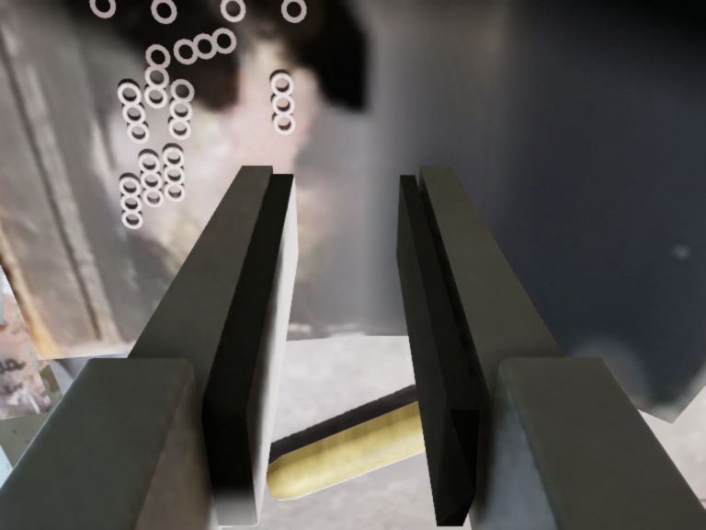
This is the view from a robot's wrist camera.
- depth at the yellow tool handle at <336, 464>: 16 centimeters
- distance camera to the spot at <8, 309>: 24 centimeters
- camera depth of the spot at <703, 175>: 9 centimeters
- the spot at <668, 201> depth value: 9 centimeters
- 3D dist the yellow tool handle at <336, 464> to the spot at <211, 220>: 11 centimeters
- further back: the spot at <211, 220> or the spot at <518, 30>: the spot at <518, 30>
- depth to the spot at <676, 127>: 9 centimeters
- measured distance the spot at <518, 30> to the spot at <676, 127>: 3 centimeters
